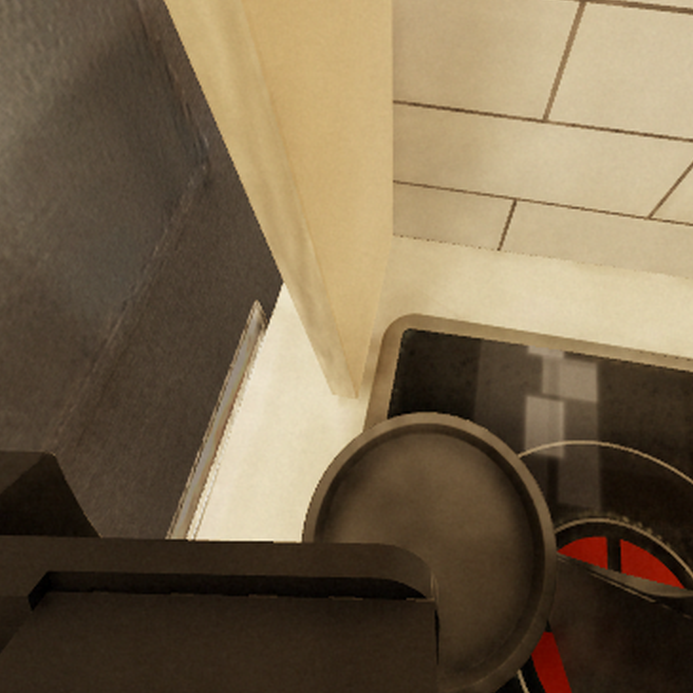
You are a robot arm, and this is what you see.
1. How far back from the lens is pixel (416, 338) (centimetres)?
18.4 cm
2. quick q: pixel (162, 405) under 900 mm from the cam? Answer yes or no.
yes
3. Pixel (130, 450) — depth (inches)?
19.6 in
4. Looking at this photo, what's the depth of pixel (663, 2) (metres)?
0.089 m
